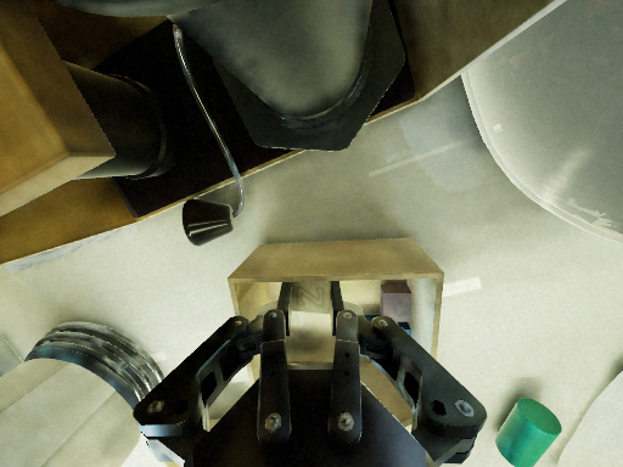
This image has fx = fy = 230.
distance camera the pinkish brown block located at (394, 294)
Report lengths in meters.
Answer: 0.185 meters or so.
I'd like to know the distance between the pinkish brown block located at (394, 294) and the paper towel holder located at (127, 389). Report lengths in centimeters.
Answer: About 29.7 centimeters, straight-line.
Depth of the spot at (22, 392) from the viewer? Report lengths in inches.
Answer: Depth: 7.7 inches.
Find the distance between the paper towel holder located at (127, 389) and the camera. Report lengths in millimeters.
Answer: Approximately 249 millimeters.
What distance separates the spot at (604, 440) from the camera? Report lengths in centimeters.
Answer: Roughly 22.5 centimeters from the viewpoint.
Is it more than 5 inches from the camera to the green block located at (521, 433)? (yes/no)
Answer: Yes
